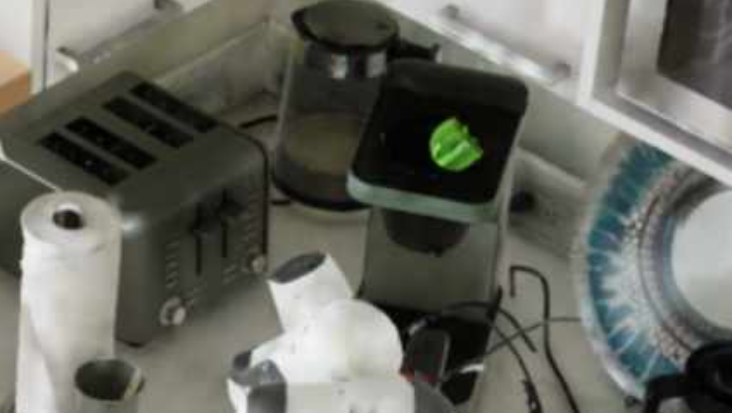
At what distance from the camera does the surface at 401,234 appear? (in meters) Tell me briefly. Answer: Roughly 4.1 m from the viewpoint.
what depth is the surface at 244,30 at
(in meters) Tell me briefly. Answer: Looks like 4.7 m.
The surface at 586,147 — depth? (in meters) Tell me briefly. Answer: Looks like 4.5 m.
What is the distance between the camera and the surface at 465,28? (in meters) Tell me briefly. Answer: Maybe 3.9 m.
